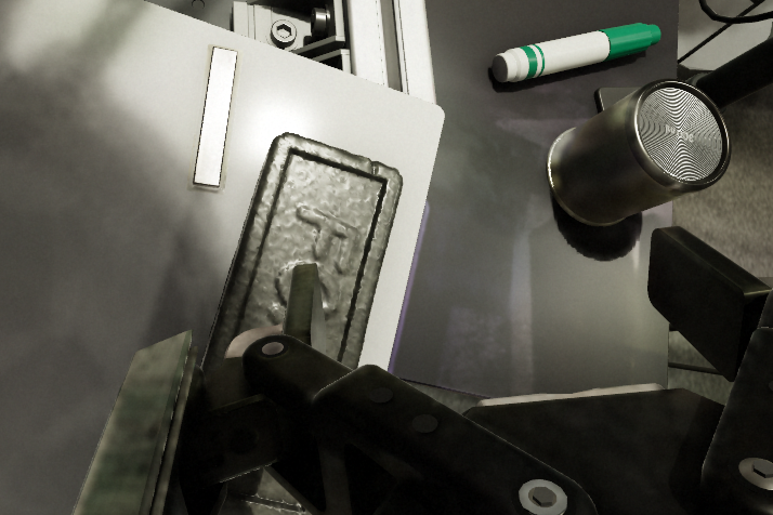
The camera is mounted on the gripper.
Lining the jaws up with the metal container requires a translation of 0.099 meters right and 0.000 meters up.
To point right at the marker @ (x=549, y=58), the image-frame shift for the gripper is up.
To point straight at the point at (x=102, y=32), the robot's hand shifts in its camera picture up.
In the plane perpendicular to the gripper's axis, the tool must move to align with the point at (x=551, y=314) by 0.072 meters right and 0.090 meters down.
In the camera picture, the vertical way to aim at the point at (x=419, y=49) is up.
